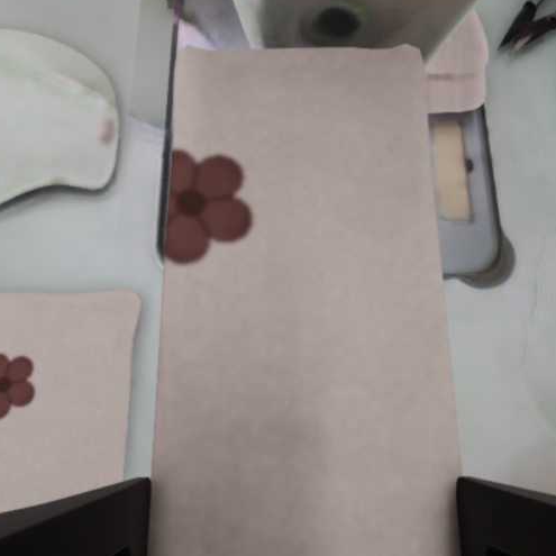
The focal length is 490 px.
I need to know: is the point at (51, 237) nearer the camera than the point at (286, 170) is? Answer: nope
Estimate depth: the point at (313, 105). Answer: 12.8 cm
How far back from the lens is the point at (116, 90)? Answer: 27.9 cm
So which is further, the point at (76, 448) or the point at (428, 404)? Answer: the point at (76, 448)
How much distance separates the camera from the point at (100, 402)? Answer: 22.9 cm
